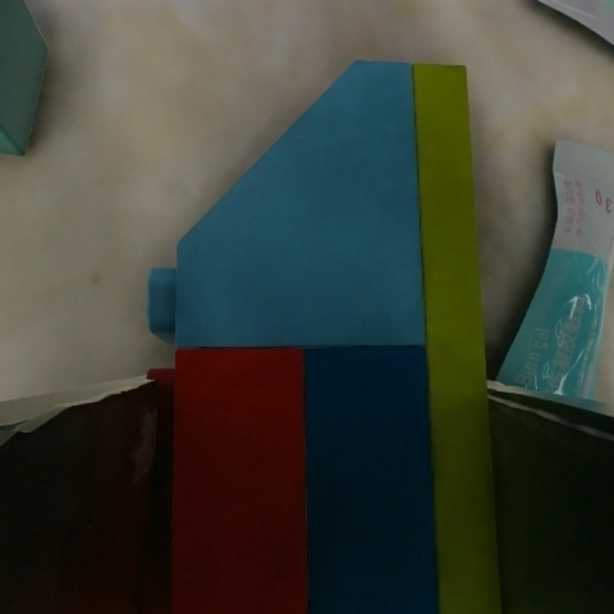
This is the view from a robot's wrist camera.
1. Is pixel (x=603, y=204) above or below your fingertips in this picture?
In the picture, pixel (x=603, y=204) is above the fingertips.
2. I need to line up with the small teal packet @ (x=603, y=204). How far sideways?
The lateral offset of the small teal packet @ (x=603, y=204) from the gripper fingertips is 64 mm to the right.
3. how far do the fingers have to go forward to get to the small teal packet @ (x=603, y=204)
Ignoring sideways offset, the small teal packet @ (x=603, y=204) is ahead of the fingertips along the tool axis by 38 mm.
